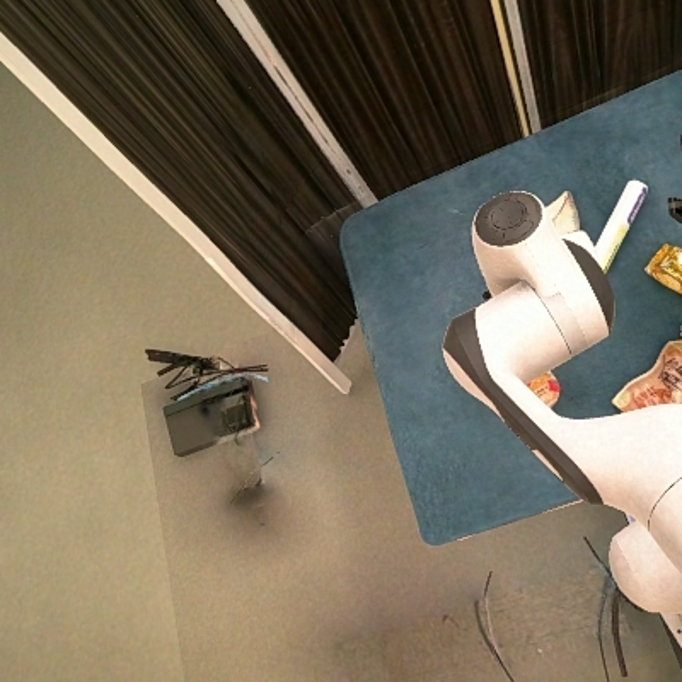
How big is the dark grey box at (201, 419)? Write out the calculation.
Actual span ≈ 30.2 cm
Edges: (168, 432), (255, 401)
Span in the image = √((255 − 168)² + (432 − 401)²) = 92 px
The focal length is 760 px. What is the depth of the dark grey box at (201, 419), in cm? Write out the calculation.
Depth = focal length × actual span ÷ span in the image = 760 × 30.2 ÷ 92 = 249.5 cm
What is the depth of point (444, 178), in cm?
157.1
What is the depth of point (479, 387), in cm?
75.3
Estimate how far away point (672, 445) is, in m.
0.586
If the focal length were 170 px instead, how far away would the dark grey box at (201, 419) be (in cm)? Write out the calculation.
Depth = focal length × actual span ÷ span in the image = 170 × 30.2 ÷ 92 = 55.8 cm
